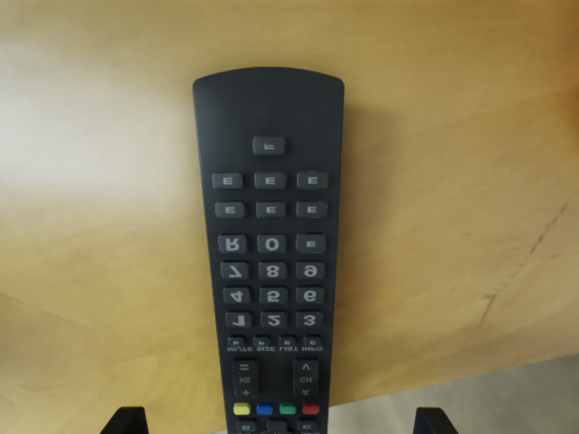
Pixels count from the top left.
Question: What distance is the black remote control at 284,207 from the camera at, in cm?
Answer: I'd estimate 6.9 centimetres.

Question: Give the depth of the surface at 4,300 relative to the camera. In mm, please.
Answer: The depth is 107 millimetres.

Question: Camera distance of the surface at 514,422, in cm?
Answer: Roughly 24.9 centimetres.

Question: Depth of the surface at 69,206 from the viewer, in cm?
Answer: 9.6 centimetres.

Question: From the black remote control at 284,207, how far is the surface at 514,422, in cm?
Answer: Best guess: 42.0 centimetres.

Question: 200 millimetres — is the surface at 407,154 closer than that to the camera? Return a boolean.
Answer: true

